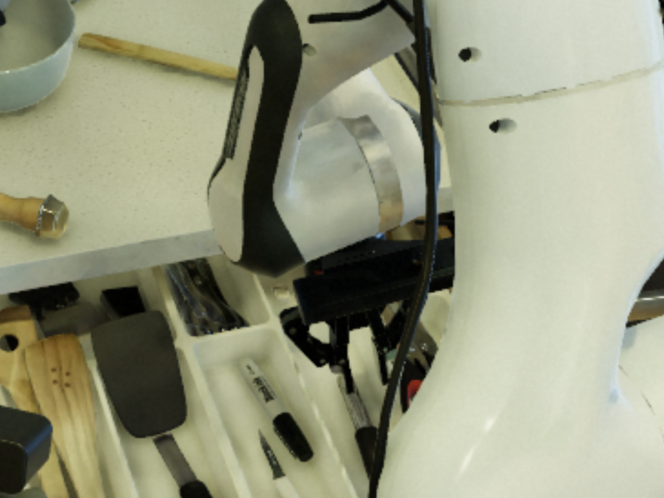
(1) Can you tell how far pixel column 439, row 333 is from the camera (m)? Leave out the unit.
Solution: 1.49
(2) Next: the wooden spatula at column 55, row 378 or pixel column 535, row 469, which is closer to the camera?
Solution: pixel column 535, row 469
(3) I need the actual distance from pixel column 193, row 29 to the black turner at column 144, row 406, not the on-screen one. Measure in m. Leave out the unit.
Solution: 0.45
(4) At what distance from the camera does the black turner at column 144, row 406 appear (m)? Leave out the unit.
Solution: 1.36
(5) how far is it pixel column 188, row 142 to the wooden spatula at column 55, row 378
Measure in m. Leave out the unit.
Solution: 0.28
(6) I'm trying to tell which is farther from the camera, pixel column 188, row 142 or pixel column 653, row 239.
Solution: pixel column 188, row 142
